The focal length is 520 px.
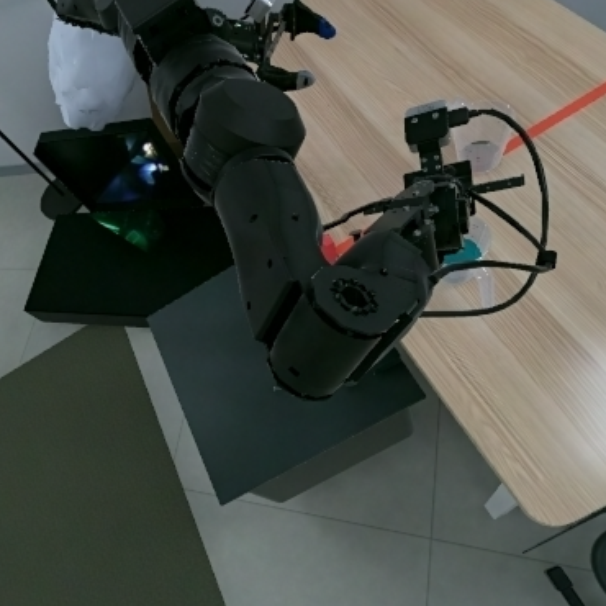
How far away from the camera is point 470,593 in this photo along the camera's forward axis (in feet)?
4.413

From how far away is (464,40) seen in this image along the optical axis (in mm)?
1122

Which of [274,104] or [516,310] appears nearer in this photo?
[274,104]

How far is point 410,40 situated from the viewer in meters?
1.158

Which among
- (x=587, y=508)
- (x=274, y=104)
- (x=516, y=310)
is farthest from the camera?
(x=516, y=310)

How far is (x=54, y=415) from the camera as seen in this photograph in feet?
5.954

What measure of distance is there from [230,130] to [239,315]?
80.6cm

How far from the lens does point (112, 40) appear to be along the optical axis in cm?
153.3

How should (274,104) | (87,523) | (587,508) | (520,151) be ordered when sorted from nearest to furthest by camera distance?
(274,104) < (587,508) < (520,151) < (87,523)

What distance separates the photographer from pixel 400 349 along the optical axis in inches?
65.31

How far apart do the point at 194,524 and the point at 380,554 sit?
557mm

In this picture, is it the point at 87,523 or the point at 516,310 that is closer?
the point at 516,310

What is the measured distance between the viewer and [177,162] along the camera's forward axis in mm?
1853

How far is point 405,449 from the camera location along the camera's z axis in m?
1.527

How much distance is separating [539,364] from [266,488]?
0.666 metres

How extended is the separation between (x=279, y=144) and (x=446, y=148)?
65.9 cm

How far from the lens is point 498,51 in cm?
108.9

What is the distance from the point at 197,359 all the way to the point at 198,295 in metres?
0.168

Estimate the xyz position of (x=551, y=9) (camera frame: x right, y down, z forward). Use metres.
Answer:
(0.447, -0.547, 1.104)

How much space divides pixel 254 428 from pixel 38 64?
5.324 ft

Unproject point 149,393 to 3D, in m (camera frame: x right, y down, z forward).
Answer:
(-0.559, 0.330, 1.775)

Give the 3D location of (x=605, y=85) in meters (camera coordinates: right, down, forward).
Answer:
(0.494, -0.362, 1.002)

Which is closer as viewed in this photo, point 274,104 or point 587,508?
point 274,104
